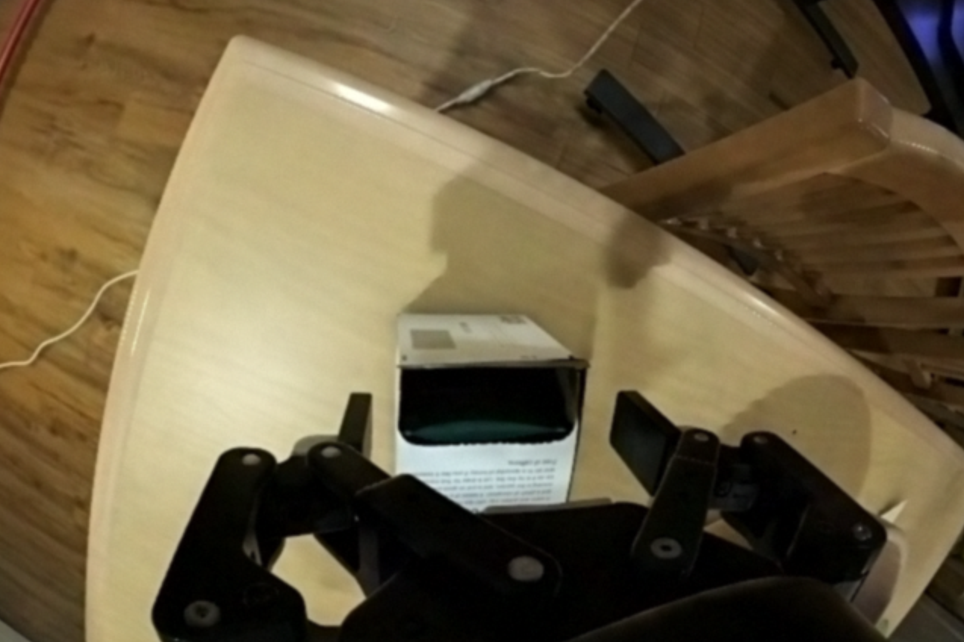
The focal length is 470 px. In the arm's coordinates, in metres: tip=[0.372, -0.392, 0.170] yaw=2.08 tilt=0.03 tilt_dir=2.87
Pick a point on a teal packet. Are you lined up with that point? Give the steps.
Teal packet: pixel (442, 415)
Spot straight below the gripper: (463, 342)
Offset right in the image ≈ -0.017 m
Offset up in the image ≈ -0.009 m
Image right, in the arm's axes = (cos(yaw), sin(yaw)) = (cos(2.08), sin(2.08)) = (-0.487, 0.873)
Image up, in the arm's axes = (-sin(yaw), cos(yaw)) = (-0.873, -0.487)
Move = offset right * image right + offset up * image up = -0.017 * (-0.487, 0.873) + (-0.009) * (-0.873, -0.487) = (0.016, -0.010) m
Goal = tip + move = (0.372, -0.392) + (0.016, -0.010) = (0.388, -0.402) m
Length of the move = sqrt(0.016^2 + (-0.010)^2) = 0.019 m
Lined up (within 0.02 m)? 0.019 < 0.02, so yes
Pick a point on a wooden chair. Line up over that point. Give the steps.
Wooden chair: pixel (864, 223)
Spot straight below the gripper: (463, 342)
Offset right in the image ≈ 0.369 m
Offset up in the image ≈ 0.084 m
Image right, in the arm's axes = (cos(yaw), sin(yaw)) = (cos(2.08), sin(2.08)) = (-0.487, 0.873)
Image up, in the arm's axes = (-sin(yaw), cos(yaw)) = (-0.873, -0.487)
Move = offset right * image right + offset up * image up = 0.369 * (-0.487, 0.873) + 0.084 * (-0.873, -0.487) = (-0.253, 0.281) m
Goal = tip + move = (0.372, -0.392) + (-0.253, 0.281) = (0.119, -0.111) m
Length of the move = sqrt((-0.253)^2 + 0.281^2) = 0.378 m
Already lined up (within 0.02 m)? 0.378 >= 0.02, so no
